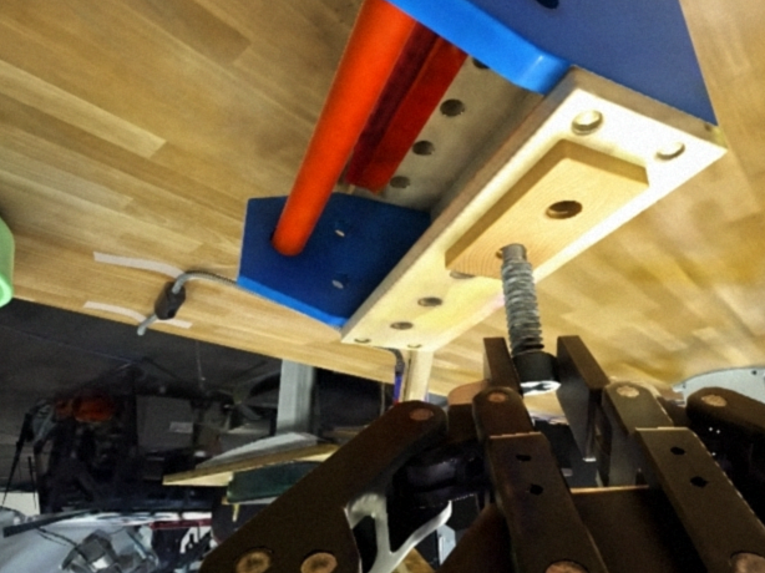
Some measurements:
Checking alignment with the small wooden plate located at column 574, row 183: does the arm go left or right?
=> right
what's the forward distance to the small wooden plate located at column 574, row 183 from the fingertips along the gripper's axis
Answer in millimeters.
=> approximately 31 mm
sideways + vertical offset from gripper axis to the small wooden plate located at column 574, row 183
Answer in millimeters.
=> right 19 mm, up 54 mm
